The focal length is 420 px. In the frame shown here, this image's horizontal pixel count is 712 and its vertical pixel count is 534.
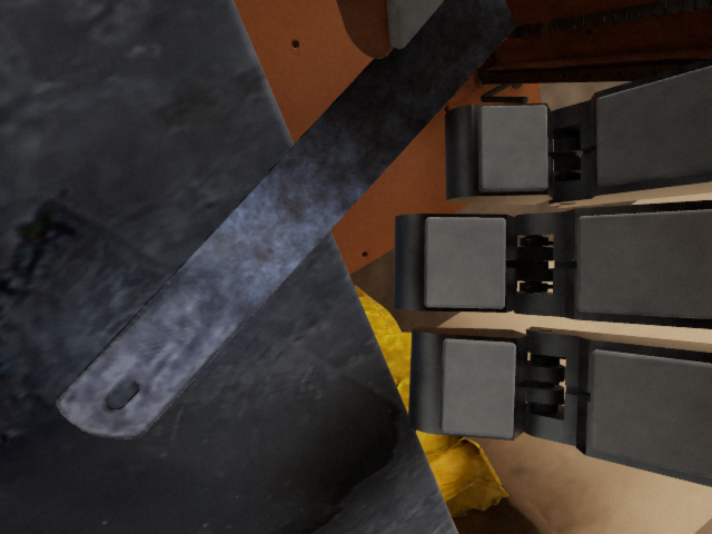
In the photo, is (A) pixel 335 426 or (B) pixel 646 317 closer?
(B) pixel 646 317

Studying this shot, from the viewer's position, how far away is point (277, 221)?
0.412ft

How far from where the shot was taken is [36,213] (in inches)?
5.72

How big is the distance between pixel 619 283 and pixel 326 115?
0.301ft

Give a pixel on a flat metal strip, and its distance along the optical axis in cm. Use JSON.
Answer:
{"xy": [456, 30], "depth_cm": 13.0}

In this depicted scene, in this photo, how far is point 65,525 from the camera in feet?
0.631

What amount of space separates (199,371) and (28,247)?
0.080 metres

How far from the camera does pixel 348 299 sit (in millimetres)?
213

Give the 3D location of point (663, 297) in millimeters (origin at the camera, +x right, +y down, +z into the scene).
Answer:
(76, 8, 103)

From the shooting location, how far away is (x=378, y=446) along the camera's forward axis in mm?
262

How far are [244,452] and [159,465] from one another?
0.040 metres

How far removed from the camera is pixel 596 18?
0.476m

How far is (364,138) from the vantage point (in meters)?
0.129

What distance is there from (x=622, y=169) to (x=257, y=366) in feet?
0.556

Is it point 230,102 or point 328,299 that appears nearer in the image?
point 230,102

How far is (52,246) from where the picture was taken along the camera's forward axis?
151 mm

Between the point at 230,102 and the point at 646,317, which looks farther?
the point at 230,102

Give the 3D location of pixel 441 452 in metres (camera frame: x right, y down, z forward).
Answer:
(0.148, 0.321, 0.723)
